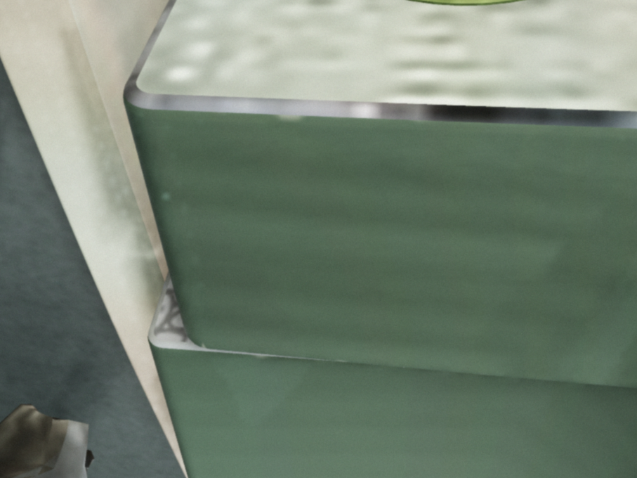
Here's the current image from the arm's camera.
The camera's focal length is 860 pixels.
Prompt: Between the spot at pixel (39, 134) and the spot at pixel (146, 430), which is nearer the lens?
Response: The spot at pixel (39, 134)

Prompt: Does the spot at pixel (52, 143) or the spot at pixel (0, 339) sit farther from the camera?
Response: The spot at pixel (0, 339)

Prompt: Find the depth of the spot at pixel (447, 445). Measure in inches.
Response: About 2.5in

